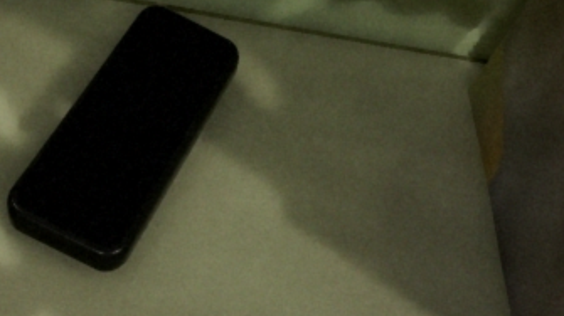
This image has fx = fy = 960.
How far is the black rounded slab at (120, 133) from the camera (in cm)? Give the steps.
Physical span ~ 5.8 cm
Endpoints: (72, 105), (180, 168)
Apparent span = sqrt((180 - 72)**2 + (168 - 105)**2) = 125 px
Distance = focal length * physical span / apparent span = 960 * 5.8 / 125 = 44.5 cm
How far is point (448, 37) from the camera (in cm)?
56.8
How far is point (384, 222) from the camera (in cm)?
49.3
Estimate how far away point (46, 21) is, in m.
0.49
